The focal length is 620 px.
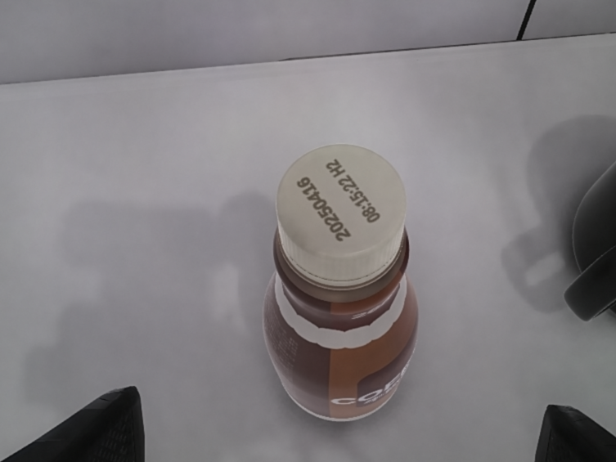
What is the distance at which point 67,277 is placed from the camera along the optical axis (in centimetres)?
32.0

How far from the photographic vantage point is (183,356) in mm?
300

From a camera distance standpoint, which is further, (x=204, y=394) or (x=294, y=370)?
(x=204, y=394)

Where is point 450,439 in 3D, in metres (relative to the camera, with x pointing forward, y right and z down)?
(0.278, 0.064, 0.094)

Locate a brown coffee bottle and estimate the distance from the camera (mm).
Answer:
[316, 343], 191 mm

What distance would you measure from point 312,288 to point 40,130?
0.264 meters

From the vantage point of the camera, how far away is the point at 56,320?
1.019 feet

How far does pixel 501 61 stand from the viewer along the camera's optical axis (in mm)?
366

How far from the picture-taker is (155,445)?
0.283 metres

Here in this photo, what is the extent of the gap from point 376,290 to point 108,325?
0.625 feet

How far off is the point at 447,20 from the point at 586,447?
0.302 meters

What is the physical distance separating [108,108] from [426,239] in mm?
200

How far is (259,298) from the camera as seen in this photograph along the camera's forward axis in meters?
0.311

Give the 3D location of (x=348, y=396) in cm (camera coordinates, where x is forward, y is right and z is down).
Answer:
(22.0, 1.4, 5.9)

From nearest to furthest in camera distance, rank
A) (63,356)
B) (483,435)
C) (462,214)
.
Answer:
(483,435)
(63,356)
(462,214)

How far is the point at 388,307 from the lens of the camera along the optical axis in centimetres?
18.3

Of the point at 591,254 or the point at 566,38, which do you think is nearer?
the point at 591,254

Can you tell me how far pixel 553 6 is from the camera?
350 mm
